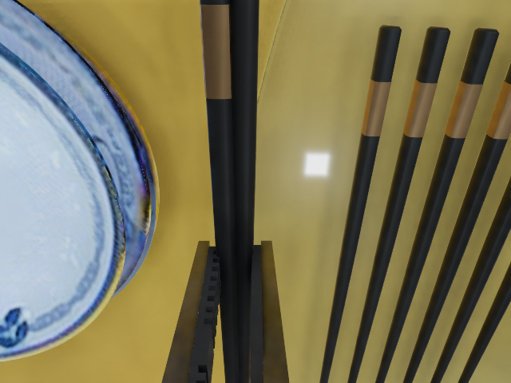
Question: How far into the scene is pixel (493, 329), counting from the camera?
a: 22.1 centimeters
b: 10.5 centimeters
Answer: a

Question: wrist view, how much up or down to line the jaws with pixel (462, 298)?
a: 6.9 centimeters down
b: 6.9 centimeters up
Answer: a

Question: Current distance from fingertips to pixel (442, 201)?
a: 6.7 centimeters
b: 9.7 centimeters
Answer: b

Question: gripper to pixel (462, 298): go left or go right?
a: left
b: right
Answer: b

Question: To get my fingers lined up with pixel (493, 329), which way and how far do I move sideways?
a: 13.5 centimeters left
b: 13.5 centimeters right
Answer: b

Question: Please tell me how far I should go up or down in the gripper frame to center on pixel (493, 329).
a: 8.8 centimeters up
b: 8.8 centimeters down
Answer: b

